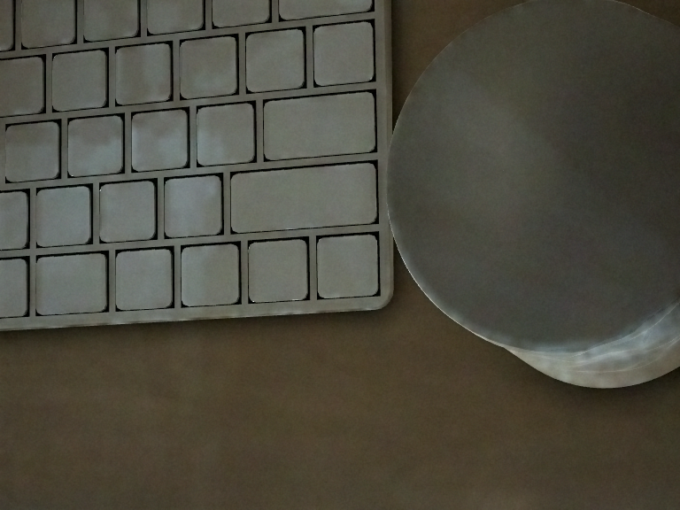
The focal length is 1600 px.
1. Check whether the distance from the camera to the point at [275, 221] exceeds 90 centimetres.
nope
2. Not the pixel distance, the real one: how far is the point at [275, 221] from the point at [142, 452]? Round it.
7 centimetres
3. Tell me how far into the scene the point at [599, 497] sits, measured from the camera. Round it.
39 centimetres
4. Does the point at [357, 111] fall at a range of less than 20 centimetres from the camera?
nope
5. please estimate depth for the point at [142, 452]
Round it.
42 centimetres
6. Give the depth of the point at [321, 115] relative to the camera. Round it.
41 centimetres
